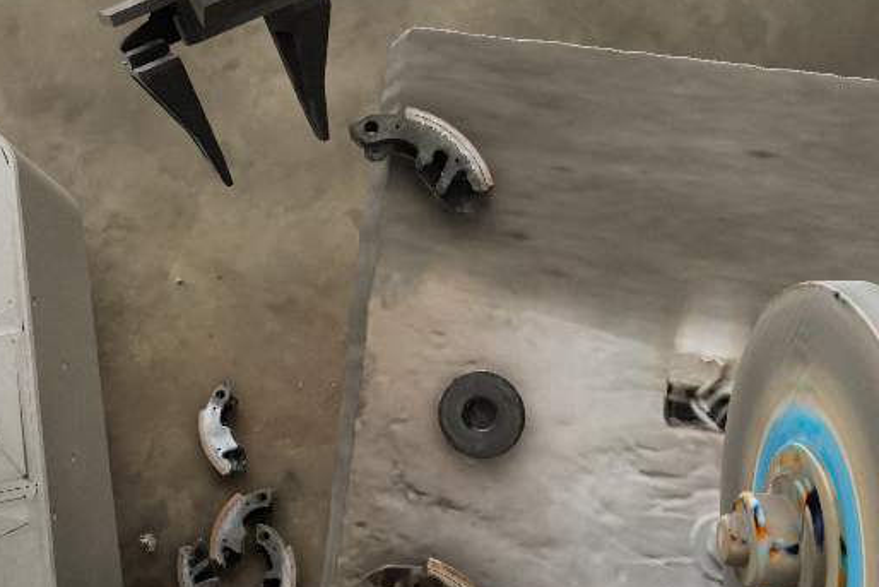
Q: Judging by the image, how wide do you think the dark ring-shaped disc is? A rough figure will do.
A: About 0.05 meters.
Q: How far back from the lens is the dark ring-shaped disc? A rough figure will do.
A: About 0.57 meters.
